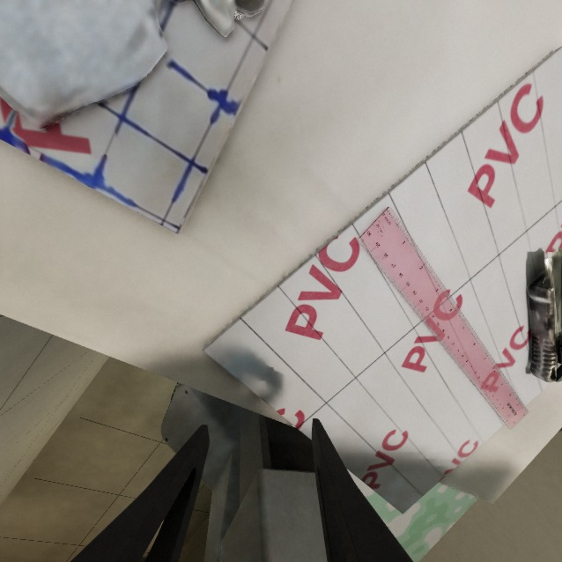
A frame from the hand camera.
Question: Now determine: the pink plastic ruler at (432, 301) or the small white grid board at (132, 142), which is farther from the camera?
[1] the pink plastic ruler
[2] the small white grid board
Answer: 1

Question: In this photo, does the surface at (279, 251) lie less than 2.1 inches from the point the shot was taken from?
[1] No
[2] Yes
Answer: 1

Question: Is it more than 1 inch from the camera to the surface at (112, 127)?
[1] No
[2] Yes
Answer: 2

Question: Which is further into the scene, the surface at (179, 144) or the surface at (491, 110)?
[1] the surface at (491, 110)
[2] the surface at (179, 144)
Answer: 1

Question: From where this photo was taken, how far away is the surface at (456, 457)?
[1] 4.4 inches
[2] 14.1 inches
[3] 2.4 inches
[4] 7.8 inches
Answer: 4

